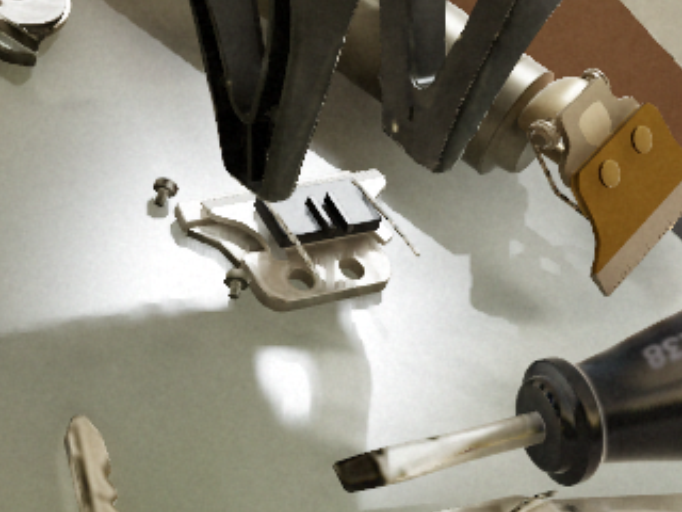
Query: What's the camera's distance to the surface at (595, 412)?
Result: 361 mm.
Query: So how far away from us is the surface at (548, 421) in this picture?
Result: 365 mm.
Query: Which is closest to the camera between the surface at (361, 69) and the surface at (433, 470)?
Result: The surface at (433, 470).
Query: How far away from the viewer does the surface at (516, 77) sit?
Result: 410 mm.
